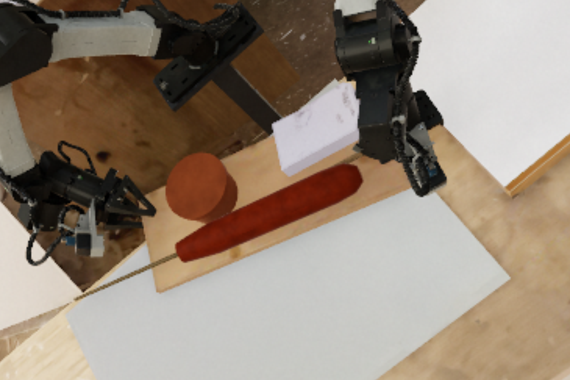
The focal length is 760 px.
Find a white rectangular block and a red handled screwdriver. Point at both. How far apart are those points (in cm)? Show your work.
White rectangular block: pixel (303, 130), depth: about 117.6 cm
Red handled screwdriver: pixel (260, 211), depth: about 115.0 cm
Gap in the image plane: about 14.4 cm
Depth gap = 117.6 - 115.0 = 2.6 cm
Total distance = sqrt(gap in the image plane^2 + depth gap^2) = sqrt(14.4^2 + 2.6^2) = 14.6 cm
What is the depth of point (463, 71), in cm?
108.7
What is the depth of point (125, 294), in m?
1.308
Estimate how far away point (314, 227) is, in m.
1.169
